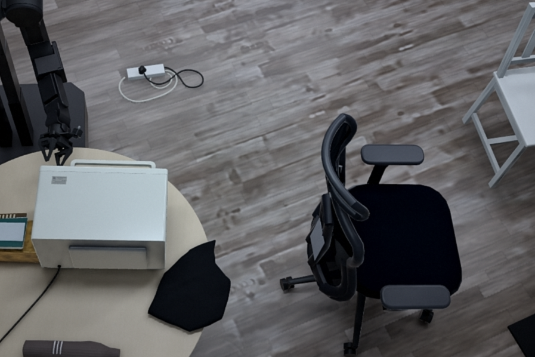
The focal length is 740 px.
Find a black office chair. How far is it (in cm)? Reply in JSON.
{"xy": [395, 234], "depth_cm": 296.9}
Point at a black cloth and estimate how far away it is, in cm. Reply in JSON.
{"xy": [190, 291], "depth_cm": 252.5}
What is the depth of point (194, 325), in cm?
247.2
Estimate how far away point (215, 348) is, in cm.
321.1
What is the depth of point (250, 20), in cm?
411.4
